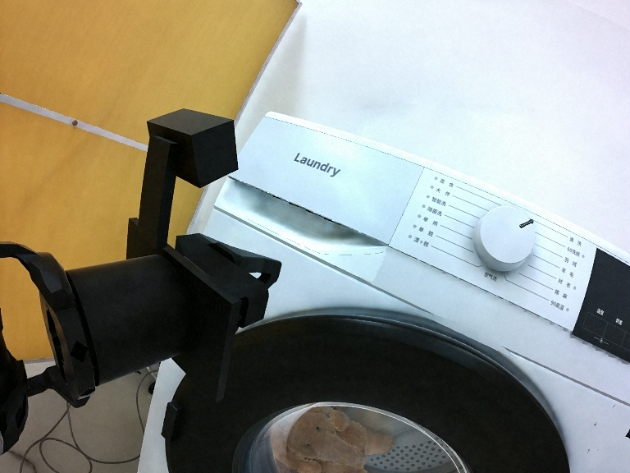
Q: Tell me which of pixel [147, 399] and pixel [346, 254] sits nearer to the lens. Tell me briefly.
A: Pixel [346, 254], by the look of it.
Q: Tell me which of pixel [215, 222] and pixel [426, 167] sits nearer to the lens. Tell me briefly.
A: Pixel [426, 167], by the look of it.
Q: Tell me which of pixel [441, 349] and pixel [400, 177] sits nearer to the lens. Tell me briefly.
A: Pixel [441, 349], by the look of it.
